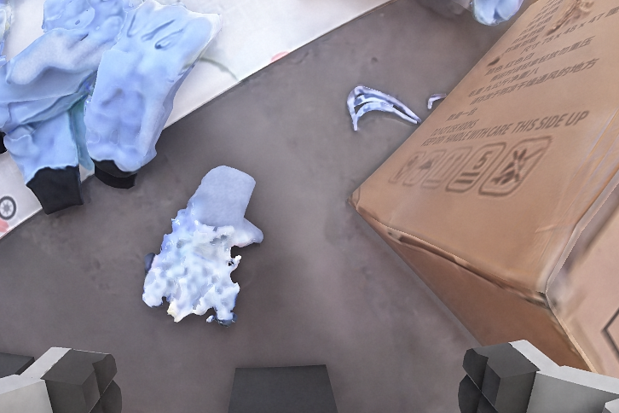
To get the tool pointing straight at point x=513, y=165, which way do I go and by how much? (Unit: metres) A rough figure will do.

0.15 metres right, then 0.04 metres up

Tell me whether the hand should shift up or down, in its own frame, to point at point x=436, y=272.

Down

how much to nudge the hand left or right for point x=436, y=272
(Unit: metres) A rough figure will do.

0.12 metres right

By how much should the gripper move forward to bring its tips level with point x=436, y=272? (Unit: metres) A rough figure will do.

About 0.22 metres

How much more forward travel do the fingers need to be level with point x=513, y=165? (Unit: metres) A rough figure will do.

About 0.16 metres

